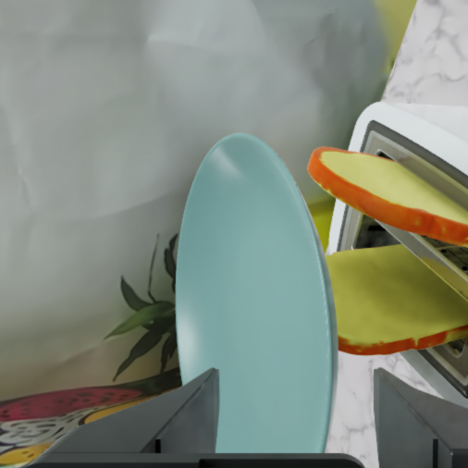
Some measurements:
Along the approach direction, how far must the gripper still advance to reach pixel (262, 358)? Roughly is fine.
approximately 13cm
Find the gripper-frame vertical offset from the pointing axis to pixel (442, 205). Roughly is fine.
up 6cm
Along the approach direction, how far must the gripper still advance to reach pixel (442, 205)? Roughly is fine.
approximately 17cm
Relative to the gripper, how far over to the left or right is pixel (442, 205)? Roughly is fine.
right 8cm
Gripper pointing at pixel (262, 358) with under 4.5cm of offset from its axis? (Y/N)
Y
